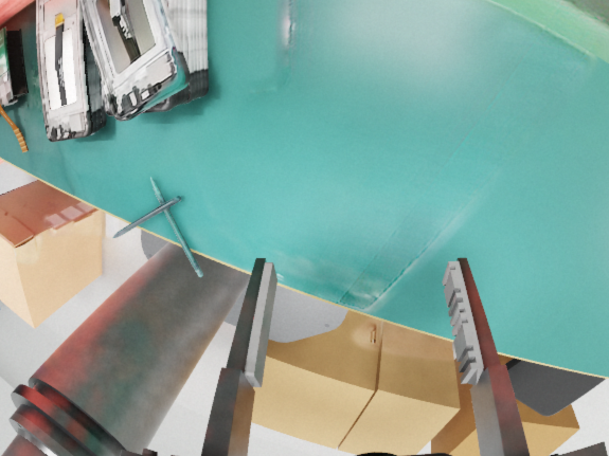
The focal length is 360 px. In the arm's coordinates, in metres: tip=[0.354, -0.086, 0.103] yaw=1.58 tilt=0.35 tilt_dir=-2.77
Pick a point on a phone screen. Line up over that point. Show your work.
Phone screen: at (130, 64)
Spot straight below the gripper: (382, 156)
Error right in the picture ~ -0.181 m
Error up in the picture ~ 0.088 m
Picture right, in the arm's axes = (cos(yaw), sin(yaw)) = (cos(1.58), sin(1.58)) = (-0.009, 1.000)
Picture up, in the arm's axes = (-sin(yaw), cos(yaw)) = (-1.000, -0.009)
Move = error right * picture right + error up * picture up = -0.181 * (-0.009, 1.000) + 0.088 * (-1.000, -0.009) = (-0.086, -0.182) m
Goal = tip + move = (0.354, -0.086) + (-0.086, -0.182) = (0.268, -0.268) m
Length of the move = sqrt((-0.086)**2 + (-0.182)**2) = 0.201 m
Lined up before moving (within 0.02 m)? 0.201 >= 0.02, so no
